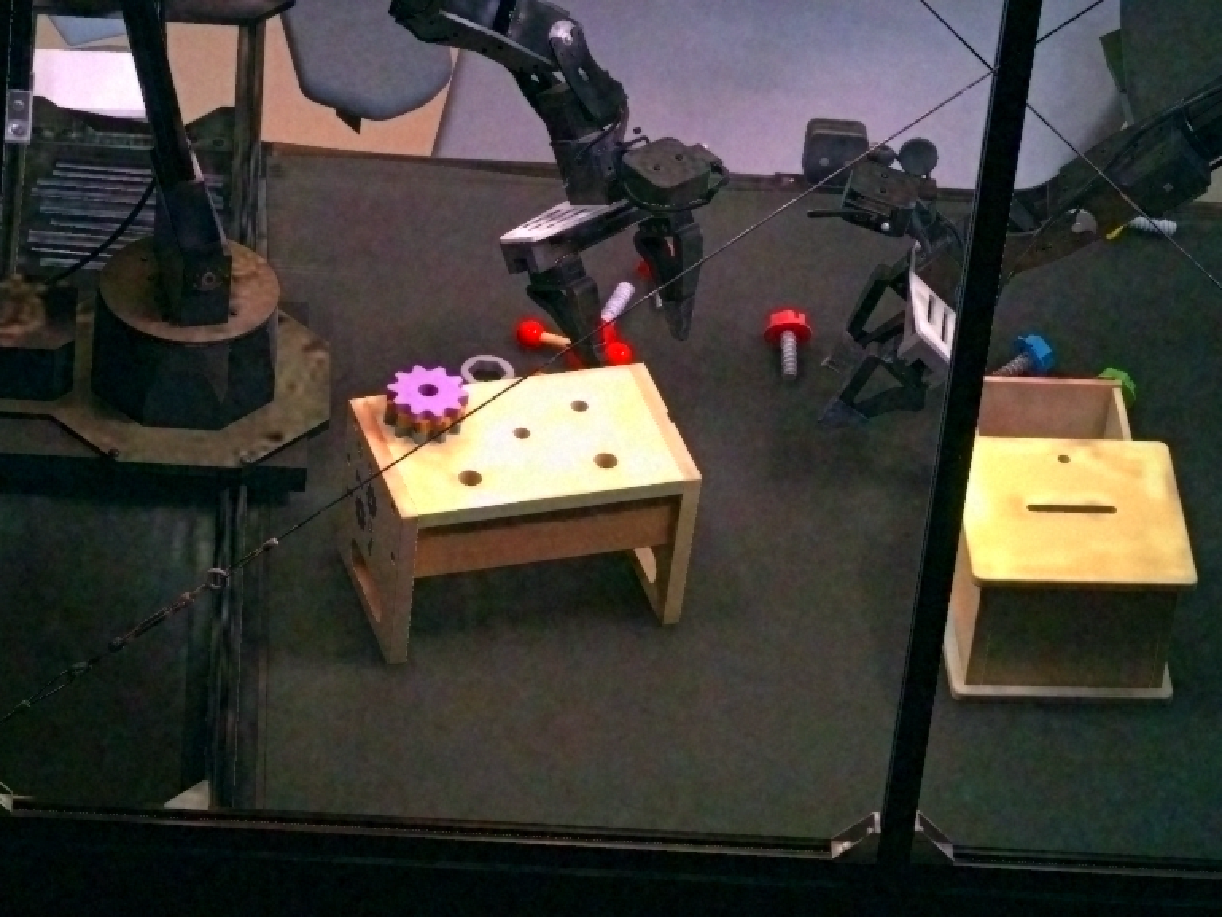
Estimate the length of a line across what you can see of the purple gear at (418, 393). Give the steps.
True span ≈ 5.3 cm
Opposite edges: (386, 391), (467, 398)
Span in pixels = √((467 − 386)² + (398 − 391)²) = 81 px
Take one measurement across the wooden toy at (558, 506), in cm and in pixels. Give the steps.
True span ≈ 25.7 cm
Opposite edges: (337, 539), (700, 486)
Span in pixels = √((700 − 337)² + (539 − 486)²) = 367 px
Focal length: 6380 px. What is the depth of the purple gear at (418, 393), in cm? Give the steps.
Depth = focal length × true span / span in pixels = 6380 × 5.3 / 81 = 417.5 cm
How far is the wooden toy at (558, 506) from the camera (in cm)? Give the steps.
Depth = focal length × true span / span in pixels = 6380 × 25.7 / 367 = 446.8 cm
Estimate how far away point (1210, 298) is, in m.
4.619
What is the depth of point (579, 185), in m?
4.299
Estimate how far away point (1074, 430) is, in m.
4.394
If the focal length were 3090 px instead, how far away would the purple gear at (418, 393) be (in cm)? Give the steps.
Depth = focal length × true span / span in pixels = 3090 × 5.3 / 81 = 202.2 cm
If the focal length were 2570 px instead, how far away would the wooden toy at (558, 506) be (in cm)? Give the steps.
Depth = focal length × true span / span in pixels = 2570 × 25.7 / 367 = 180.0 cm
